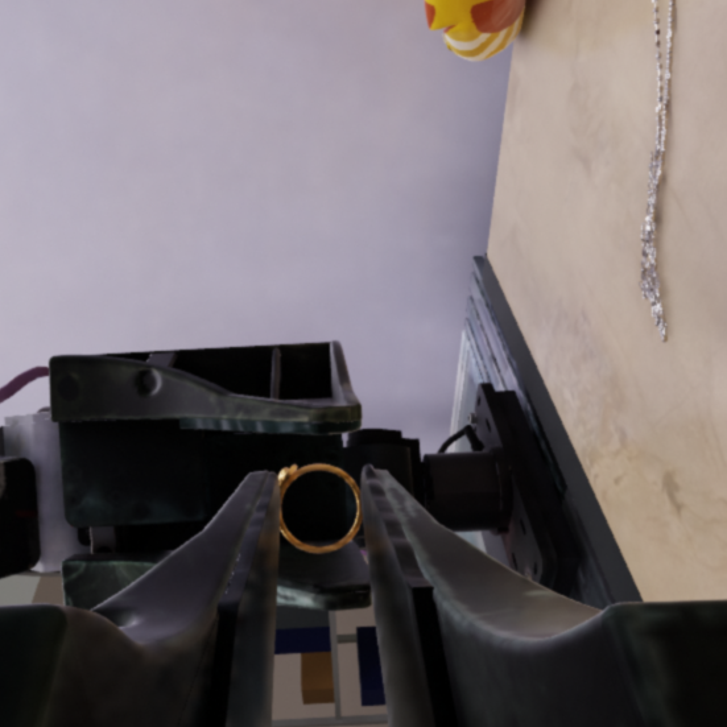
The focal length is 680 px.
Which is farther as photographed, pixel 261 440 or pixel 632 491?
pixel 632 491

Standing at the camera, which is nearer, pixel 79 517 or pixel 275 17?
pixel 79 517

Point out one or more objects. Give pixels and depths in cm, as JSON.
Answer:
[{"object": "gold ring", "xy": [292, 471], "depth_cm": 14.7}]

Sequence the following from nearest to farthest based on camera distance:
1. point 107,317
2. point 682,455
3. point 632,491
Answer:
point 682,455, point 632,491, point 107,317

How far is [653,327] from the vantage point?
34.4 cm

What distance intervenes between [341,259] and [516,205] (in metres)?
0.23

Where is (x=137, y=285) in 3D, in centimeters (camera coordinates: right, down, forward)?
(-24.9, -8.5, 73.7)

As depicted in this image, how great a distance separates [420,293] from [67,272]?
38.6 centimetres

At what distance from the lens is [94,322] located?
0.76m

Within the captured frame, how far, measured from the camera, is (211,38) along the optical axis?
60.1 cm

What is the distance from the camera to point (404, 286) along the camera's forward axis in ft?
2.51

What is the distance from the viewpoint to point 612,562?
0.40m

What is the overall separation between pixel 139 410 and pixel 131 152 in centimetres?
51.4

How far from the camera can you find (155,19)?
588 mm

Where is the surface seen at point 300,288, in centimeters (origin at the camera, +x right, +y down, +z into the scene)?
(-7.1, -8.3, 75.6)

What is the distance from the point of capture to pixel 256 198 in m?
0.69

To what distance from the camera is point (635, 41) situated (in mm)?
357

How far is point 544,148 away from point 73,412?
393mm
